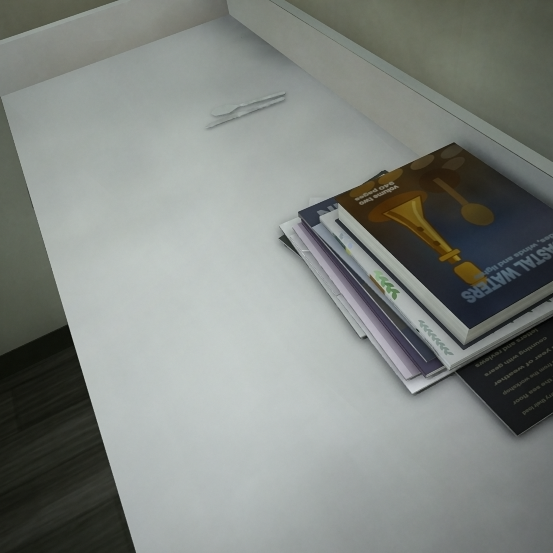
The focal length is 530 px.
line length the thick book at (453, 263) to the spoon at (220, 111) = 60.5 cm
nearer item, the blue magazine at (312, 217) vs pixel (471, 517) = pixel (471, 517)
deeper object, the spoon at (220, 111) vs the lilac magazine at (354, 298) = the spoon
